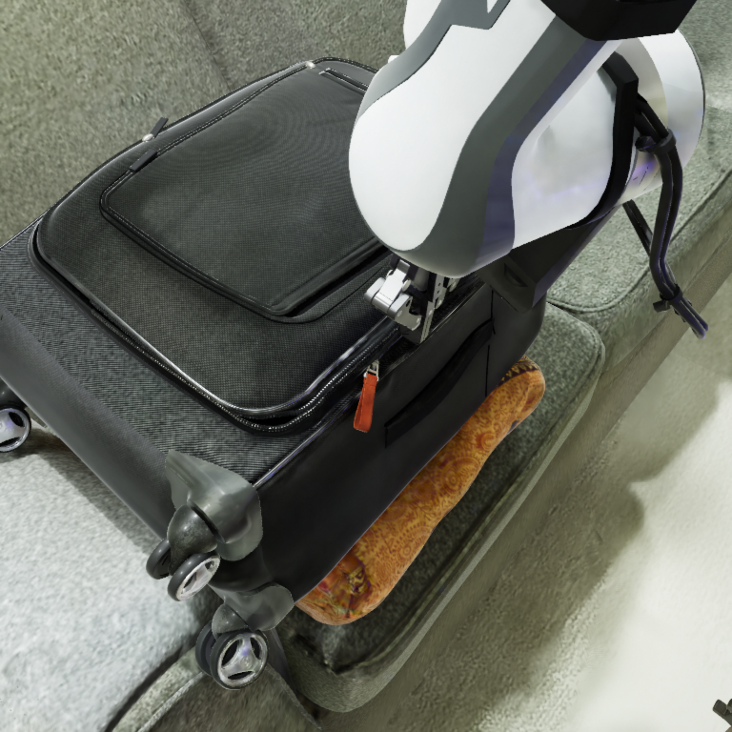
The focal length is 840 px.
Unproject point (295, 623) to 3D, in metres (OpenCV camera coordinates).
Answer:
(-0.078, 0.289, 0.945)

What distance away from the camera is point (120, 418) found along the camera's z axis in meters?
0.660

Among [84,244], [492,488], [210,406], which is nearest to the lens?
[210,406]

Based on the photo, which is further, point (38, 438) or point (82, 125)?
point (82, 125)

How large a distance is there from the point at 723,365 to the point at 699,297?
0.154 m

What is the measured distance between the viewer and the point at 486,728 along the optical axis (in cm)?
127.5

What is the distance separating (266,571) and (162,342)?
20.8cm

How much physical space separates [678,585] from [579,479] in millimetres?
244

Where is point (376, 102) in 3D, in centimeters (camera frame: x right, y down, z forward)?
(0.5, -11.4, 36.5)

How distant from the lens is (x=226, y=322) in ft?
2.150

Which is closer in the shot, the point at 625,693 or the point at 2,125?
the point at 2,125

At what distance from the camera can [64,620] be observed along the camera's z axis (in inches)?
28.60

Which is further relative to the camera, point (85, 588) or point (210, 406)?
point (85, 588)

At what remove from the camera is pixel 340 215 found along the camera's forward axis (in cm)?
71.5

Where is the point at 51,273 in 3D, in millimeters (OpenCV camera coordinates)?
(-270, -80, 726)

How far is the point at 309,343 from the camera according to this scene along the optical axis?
655 millimetres

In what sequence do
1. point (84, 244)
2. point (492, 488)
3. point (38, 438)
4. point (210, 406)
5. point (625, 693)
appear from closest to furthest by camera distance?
point (210, 406), point (84, 244), point (38, 438), point (492, 488), point (625, 693)

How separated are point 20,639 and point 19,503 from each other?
0.143m

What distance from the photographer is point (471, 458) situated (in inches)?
35.15

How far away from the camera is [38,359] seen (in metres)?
0.713

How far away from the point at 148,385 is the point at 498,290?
0.305 m

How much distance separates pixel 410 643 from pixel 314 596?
160 mm

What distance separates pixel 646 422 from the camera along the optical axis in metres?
1.586
